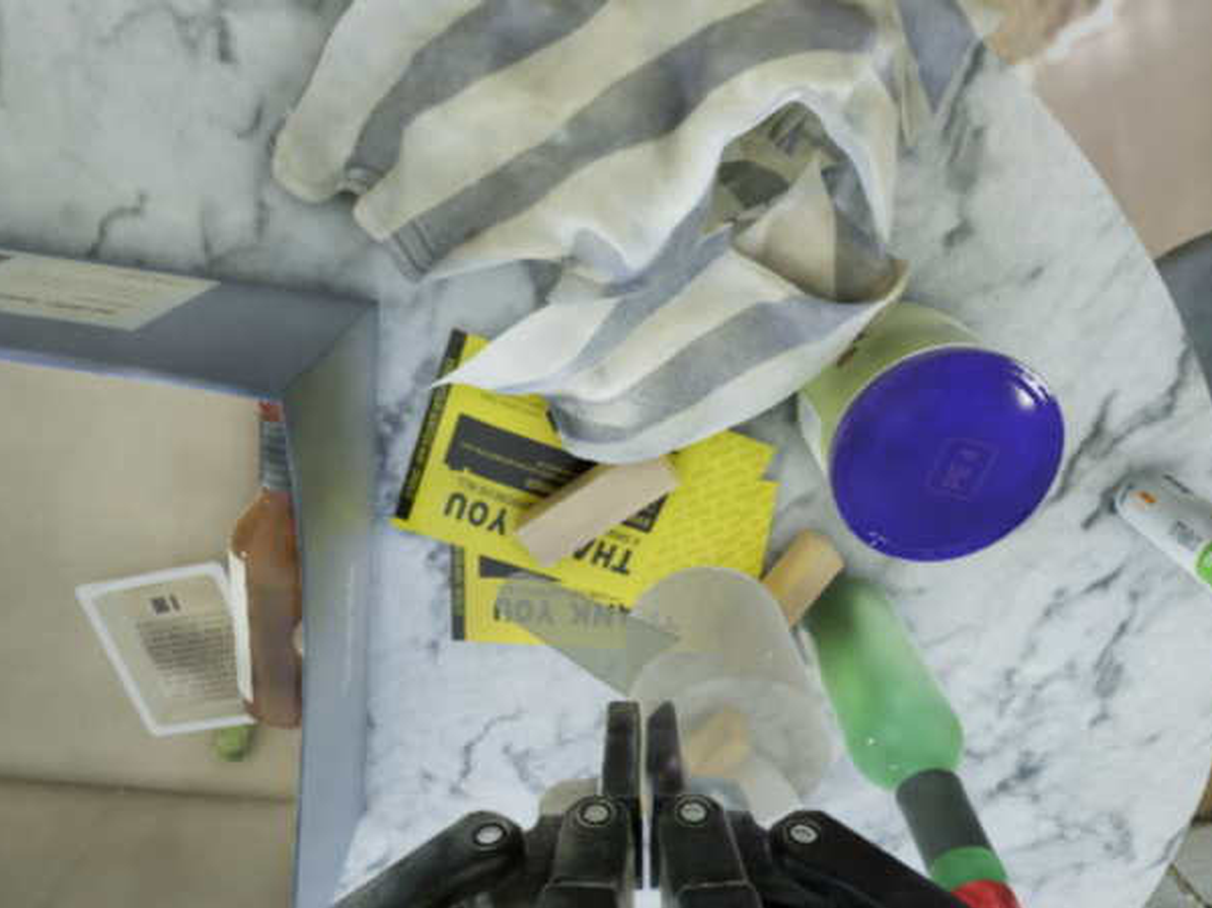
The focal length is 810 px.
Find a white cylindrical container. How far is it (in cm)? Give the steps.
Position in the image: (1204, 527)
Edges: (1167, 554), (1211, 501)
Apparent size = √((1211 − 1167)² + (554 − 501)²) = 69 px
Actual size ≈ 2.8 cm
Distance = focal length × actual size / apparent size = 810 × 2.8 / 69 = 32.9 cm
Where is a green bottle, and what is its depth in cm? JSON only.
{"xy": [848, 627], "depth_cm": 37.3}
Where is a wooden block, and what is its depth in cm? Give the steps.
Position in the image: (607, 505)
Edges: (578, 476), (611, 528)
Apparent size = √((611 − 578)² + (528 − 476)²) = 62 px
Actual size ≈ 2.8 cm
Distance = focal length × actual size / apparent size = 810 × 2.8 / 62 = 36.6 cm
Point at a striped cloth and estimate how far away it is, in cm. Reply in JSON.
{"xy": [523, 114], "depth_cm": 25.3}
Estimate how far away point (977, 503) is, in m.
0.309
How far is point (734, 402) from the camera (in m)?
0.313
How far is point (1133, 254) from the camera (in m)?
0.338
